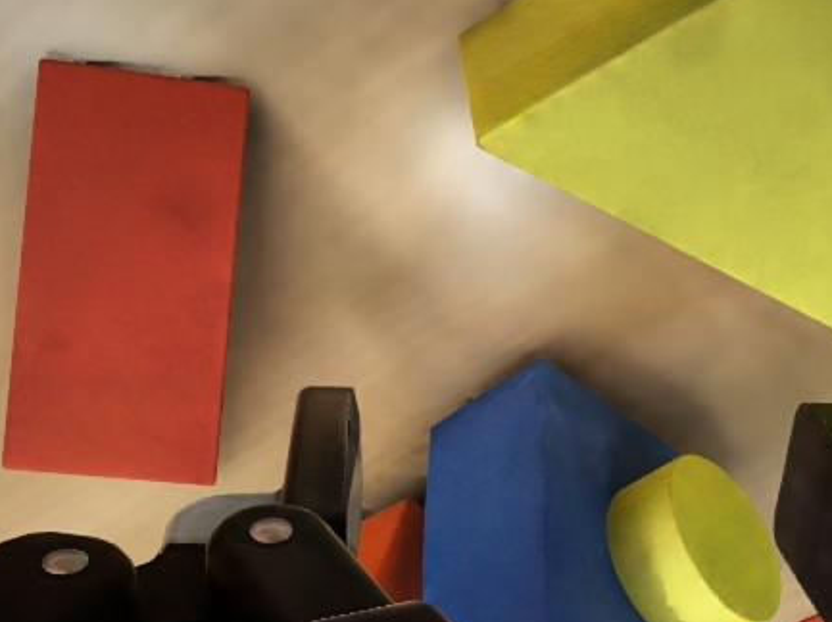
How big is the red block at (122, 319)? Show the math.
Actual span ≈ 7.2 cm
Endpoints: (108, 477), (145, 73)
Apparent span = √((145 − 108)² + (477 − 73)²) = 406 px
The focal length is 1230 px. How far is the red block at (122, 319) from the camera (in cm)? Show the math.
Distance = focal length × actual span ÷ apparent span = 1230 × 7.2 ÷ 406 = 21.8 cm
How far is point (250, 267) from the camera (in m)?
0.254
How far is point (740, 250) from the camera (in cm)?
21.4
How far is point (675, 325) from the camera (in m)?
0.274
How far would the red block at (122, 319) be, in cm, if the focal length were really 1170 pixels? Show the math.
Distance = focal length × actual span ÷ apparent span = 1170 × 7.2 ÷ 406 = 20.7 cm
